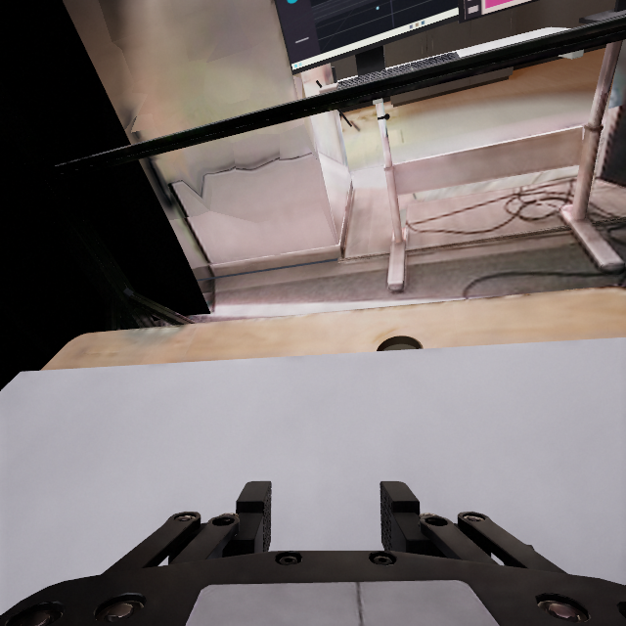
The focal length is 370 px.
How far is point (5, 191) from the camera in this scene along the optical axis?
1.252m

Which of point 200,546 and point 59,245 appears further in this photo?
point 59,245

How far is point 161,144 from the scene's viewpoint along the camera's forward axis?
1.074 m

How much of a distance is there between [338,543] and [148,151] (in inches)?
45.79

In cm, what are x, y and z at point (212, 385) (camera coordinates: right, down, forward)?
(-11.3, 8.2, 41.8)

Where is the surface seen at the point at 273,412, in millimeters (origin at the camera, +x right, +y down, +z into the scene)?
(-39, 98, 366)

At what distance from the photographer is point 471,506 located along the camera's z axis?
0.256m

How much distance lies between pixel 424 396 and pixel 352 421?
0.068 metres

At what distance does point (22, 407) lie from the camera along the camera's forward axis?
0.478 metres

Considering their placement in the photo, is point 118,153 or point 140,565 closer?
point 140,565

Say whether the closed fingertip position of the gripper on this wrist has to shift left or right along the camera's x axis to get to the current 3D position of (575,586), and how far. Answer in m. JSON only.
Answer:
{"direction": "right", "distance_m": 0.035}

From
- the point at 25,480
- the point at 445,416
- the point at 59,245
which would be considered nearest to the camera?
the point at 445,416

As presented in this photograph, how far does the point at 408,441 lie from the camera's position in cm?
30.5

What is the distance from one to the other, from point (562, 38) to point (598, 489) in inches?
37.10

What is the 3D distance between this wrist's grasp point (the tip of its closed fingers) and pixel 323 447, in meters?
0.216

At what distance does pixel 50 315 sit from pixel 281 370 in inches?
55.57

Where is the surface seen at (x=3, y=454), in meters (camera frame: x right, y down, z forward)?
(-0.349, 0.159, 0.417)

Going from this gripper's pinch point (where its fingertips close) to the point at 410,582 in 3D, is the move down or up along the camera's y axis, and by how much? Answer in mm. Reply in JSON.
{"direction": "up", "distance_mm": 21}

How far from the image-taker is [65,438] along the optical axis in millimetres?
412

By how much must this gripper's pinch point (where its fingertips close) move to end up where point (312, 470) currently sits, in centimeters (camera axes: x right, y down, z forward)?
(-0.4, 6.9, 19.4)

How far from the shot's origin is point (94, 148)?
4.344ft

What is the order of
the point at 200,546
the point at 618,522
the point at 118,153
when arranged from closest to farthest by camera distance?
1. the point at 200,546
2. the point at 618,522
3. the point at 118,153

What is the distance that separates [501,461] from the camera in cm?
27.4

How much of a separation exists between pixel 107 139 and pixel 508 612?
1.616 metres

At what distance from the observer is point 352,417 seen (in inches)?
13.29

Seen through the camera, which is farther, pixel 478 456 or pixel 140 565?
pixel 478 456

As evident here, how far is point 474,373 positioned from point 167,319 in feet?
4.505
